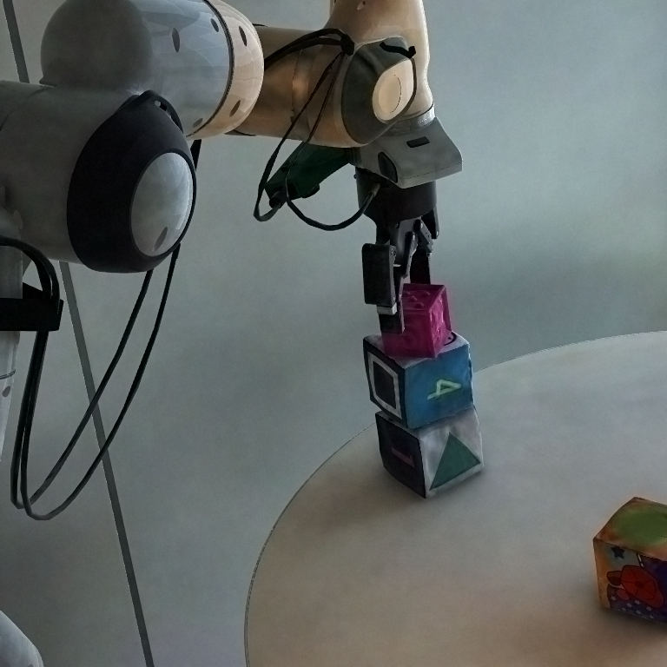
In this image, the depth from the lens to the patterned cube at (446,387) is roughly 1.65 metres.
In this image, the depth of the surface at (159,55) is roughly 1.11 metres.
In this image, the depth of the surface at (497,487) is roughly 1.69 metres.
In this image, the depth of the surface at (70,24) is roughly 1.10 metres.
